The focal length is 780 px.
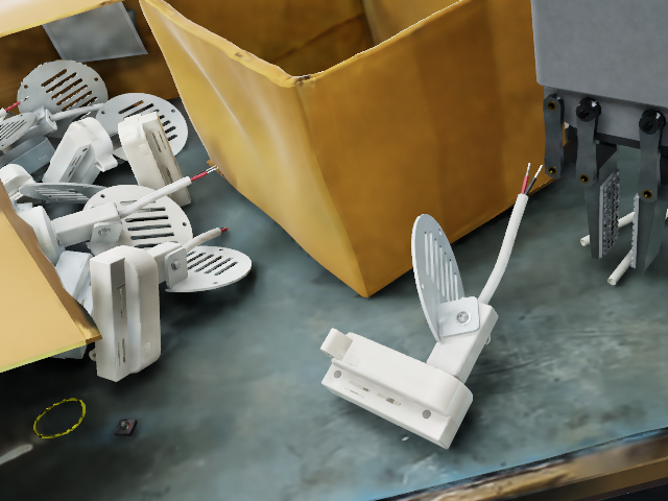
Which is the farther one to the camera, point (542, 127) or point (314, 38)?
point (314, 38)

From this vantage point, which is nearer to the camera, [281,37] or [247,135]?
[247,135]

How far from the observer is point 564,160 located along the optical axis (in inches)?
17.94

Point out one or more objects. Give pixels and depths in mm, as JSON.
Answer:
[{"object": "white fixture", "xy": [128, 275], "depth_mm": 471}]

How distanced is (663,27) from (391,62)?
141 mm

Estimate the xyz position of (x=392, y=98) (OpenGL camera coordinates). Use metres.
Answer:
(0.034, 0.087, -0.446)

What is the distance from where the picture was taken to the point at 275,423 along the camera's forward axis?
1.476ft

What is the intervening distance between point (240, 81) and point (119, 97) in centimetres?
28.9

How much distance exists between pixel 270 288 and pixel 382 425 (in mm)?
149

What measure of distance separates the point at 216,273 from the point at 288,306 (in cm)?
5.8

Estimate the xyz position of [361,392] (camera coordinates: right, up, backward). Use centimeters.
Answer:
(1.5, -7.8, -42.5)

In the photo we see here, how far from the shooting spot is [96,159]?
64.9cm

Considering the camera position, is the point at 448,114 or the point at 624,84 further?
the point at 448,114

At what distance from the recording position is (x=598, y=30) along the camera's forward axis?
1.254 feet

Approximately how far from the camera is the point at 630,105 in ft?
1.33

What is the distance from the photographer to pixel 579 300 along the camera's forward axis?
475 millimetres

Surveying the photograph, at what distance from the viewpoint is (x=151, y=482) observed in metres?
0.43

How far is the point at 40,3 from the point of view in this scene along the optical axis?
66.1cm
